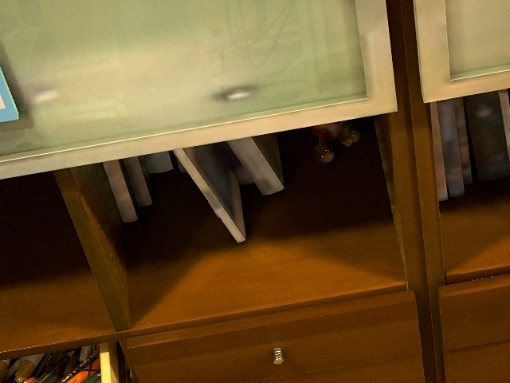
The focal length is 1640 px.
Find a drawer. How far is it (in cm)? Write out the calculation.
Position in the image: (366, 337)
Opposite edges: (134, 368), (418, 320)
Size in the image = √((418 − 134)² + (368 − 320)²) = 288 px
Real size ≈ 34.7 cm
Distance from the camera = focal length × real size ÷ size in the image = 1640 × 34.7 ÷ 288 = 197.6 cm
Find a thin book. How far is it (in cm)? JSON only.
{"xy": [224, 200], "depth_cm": 195.6}
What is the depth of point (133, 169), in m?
1.993
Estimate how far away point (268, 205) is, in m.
2.028
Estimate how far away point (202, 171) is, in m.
1.903
